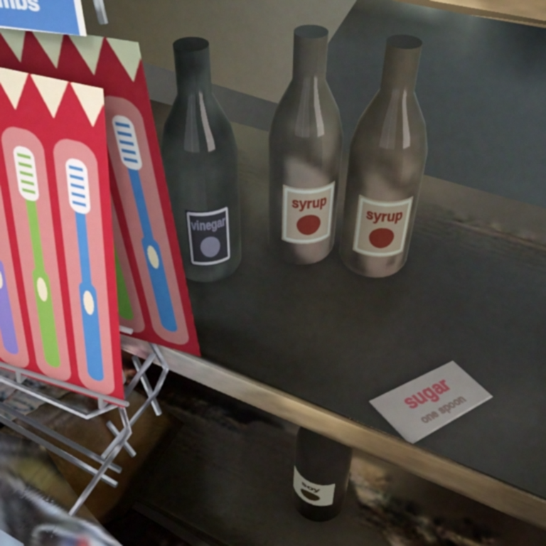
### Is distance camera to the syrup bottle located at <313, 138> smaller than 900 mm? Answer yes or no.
yes

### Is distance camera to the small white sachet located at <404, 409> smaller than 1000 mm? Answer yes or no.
yes

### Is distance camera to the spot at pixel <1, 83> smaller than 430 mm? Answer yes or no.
yes

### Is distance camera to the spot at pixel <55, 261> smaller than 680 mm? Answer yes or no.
yes

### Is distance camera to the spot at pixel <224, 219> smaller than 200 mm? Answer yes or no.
no

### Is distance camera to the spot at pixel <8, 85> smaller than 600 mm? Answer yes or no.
yes

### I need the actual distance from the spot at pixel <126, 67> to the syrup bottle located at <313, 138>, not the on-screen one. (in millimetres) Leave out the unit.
178

